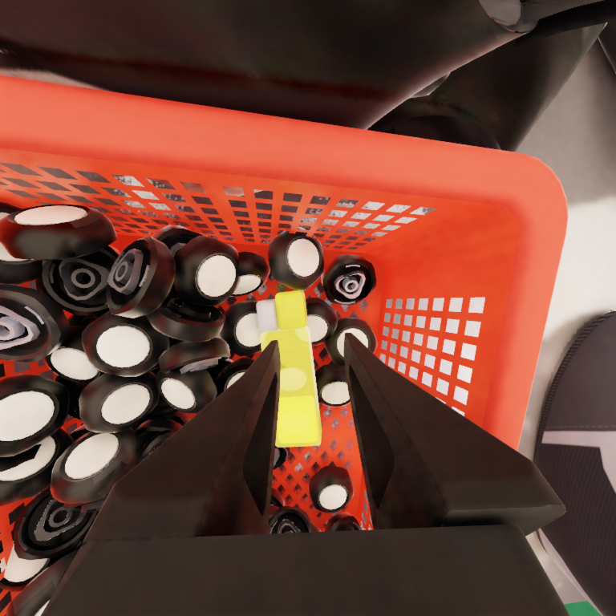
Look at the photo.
The red plastic basket @ (x=521, y=236) is how far from the camera?
(A) 0.08 metres
(B) 0.05 metres
(C) 0.12 metres
(D) 0.03 metres

A

Is the spot at pixel (x=71, y=532) or the black dial @ (x=131, y=271) the nearer one?
(A) the black dial @ (x=131, y=271)
(B) the spot at pixel (x=71, y=532)

A

Let me know the depth of the spot at pixel (x=615, y=26).
(A) 0.08 metres
(B) 0.04 metres
(C) 0.13 metres
(D) 0.03 metres

C

How far off is the spot at pixel (x=220, y=319) from the red plastic basket @ (x=521, y=236)?
(A) 0.21 metres
(B) 0.06 metres
(C) 0.12 metres

C

How far does the spot at pixel (x=506, y=233) sit from the black dial @ (x=131, y=271)?
(A) 0.13 metres
(B) 0.05 metres
(C) 0.08 metres
(D) 0.03 metres

A

More than 0.017 metres between the camera and the spot at pixel (x=395, y=529)?
(A) No
(B) Yes

B

Determine whether the spot at pixel (x=24, y=265) is positioned at a distance of less than 0.07 metres from the camera.
(A) Yes
(B) No

B

The spot at pixel (x=506, y=233) — depth?
(A) 0.08 metres
(B) 0.13 metres
(C) 0.05 metres

A

